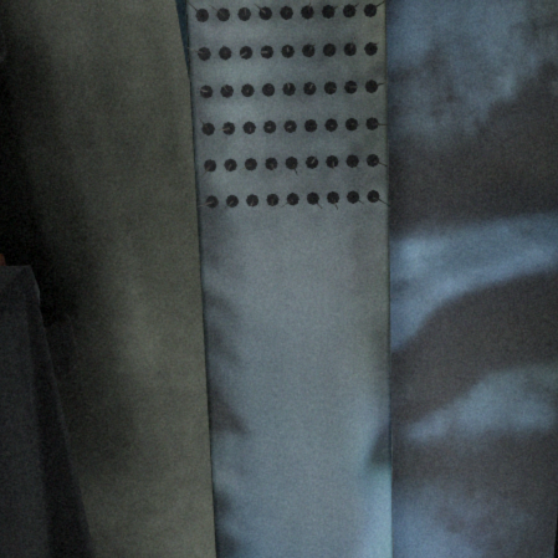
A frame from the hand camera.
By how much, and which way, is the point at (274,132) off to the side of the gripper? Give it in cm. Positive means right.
-0.3

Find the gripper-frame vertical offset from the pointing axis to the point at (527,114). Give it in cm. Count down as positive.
-1.0

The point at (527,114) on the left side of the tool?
no

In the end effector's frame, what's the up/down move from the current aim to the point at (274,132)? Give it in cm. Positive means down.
-1.0

